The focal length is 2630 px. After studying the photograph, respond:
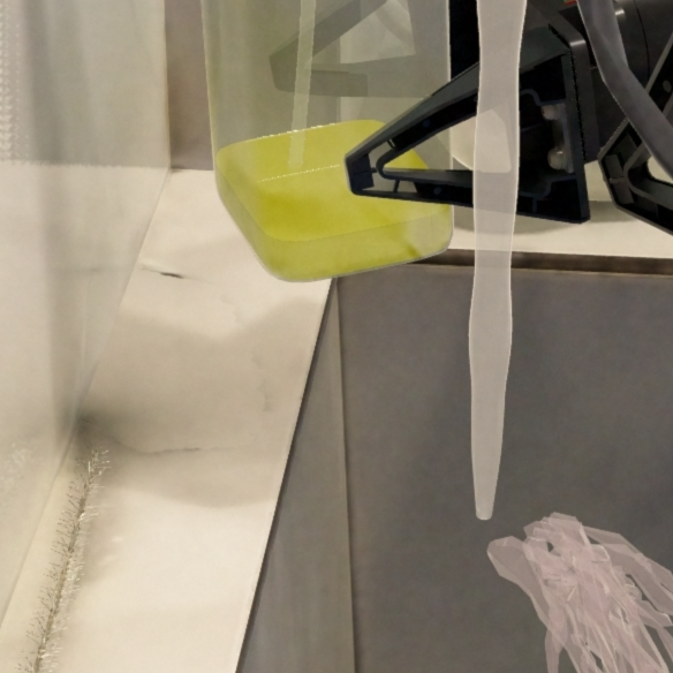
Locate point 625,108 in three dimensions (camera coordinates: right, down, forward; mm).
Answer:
(51, -41, 469)

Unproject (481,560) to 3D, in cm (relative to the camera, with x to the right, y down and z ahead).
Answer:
(6.6, 10.2, 119.7)

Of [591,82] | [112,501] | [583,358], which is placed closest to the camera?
[591,82]

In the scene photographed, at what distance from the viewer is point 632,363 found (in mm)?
1146

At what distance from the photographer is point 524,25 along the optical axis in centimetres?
90.4

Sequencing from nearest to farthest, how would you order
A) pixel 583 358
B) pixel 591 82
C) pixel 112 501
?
1. pixel 591 82
2. pixel 112 501
3. pixel 583 358

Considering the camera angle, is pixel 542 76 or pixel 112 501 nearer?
pixel 542 76

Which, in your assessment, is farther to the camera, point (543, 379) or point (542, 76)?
point (543, 379)

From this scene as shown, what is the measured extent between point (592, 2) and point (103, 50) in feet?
1.84

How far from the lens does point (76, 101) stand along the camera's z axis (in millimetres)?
979

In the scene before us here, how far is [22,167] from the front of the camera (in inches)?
35.20

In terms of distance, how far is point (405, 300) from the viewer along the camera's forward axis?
1144 millimetres

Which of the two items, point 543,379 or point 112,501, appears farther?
point 543,379

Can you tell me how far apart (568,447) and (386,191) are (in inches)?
12.10

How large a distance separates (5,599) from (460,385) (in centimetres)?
31.4

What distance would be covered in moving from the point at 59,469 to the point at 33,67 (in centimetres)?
16.3

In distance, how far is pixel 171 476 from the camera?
98.0cm

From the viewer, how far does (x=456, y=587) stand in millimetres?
1205

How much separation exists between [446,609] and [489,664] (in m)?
0.04

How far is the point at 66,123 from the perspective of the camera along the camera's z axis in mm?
963

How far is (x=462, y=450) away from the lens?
117.3cm

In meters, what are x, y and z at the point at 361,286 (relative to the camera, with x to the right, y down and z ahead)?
(0.011, -0.022, 1.143)

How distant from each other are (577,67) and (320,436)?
27.7 cm
